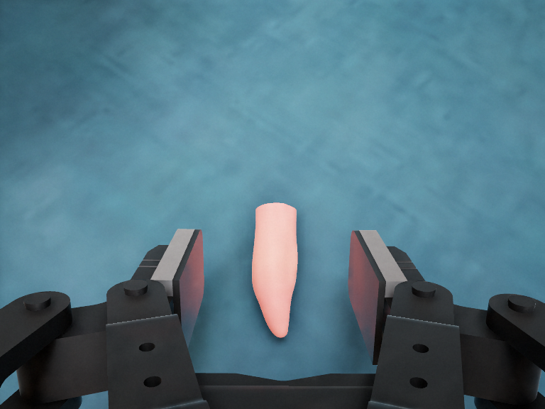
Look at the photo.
The spot at (208, 189) is how far from the camera, in centimetres? Number only.
Answer:
20.9
The spot at (69, 37) is how far from the camera, in centimetres? Number only.
Answer:
24.1
The spot at (113, 398) is how far from the camera, in centimetres? Number only.
Answer:
6.9
